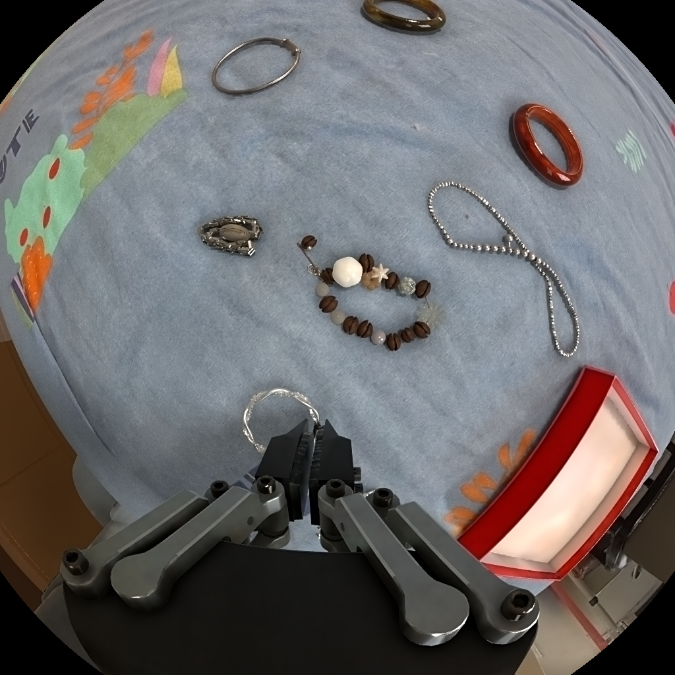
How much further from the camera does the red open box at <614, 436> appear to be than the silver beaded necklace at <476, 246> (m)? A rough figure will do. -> The red open box at <614, 436> is 0.03 m farther back.
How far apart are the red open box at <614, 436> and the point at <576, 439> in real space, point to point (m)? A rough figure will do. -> Best guess: 0.13 m.
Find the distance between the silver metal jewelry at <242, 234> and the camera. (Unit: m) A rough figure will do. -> The silver metal jewelry at <242, 234> sits about 0.16 m away.
